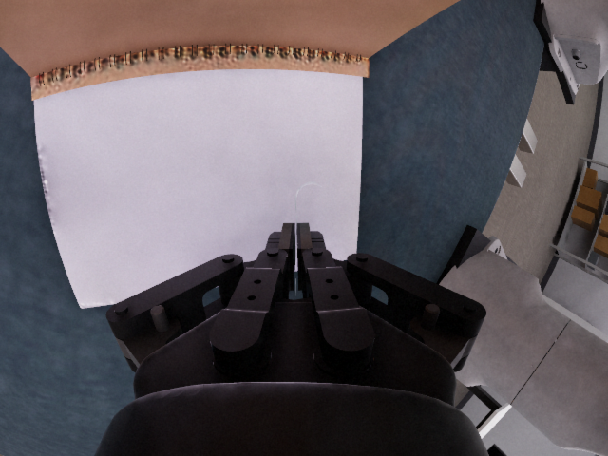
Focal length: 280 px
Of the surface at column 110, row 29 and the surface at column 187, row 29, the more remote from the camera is the surface at column 187, row 29.
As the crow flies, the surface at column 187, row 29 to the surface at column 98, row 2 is 48 millimeters.
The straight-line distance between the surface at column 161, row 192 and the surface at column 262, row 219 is 64 millimeters.
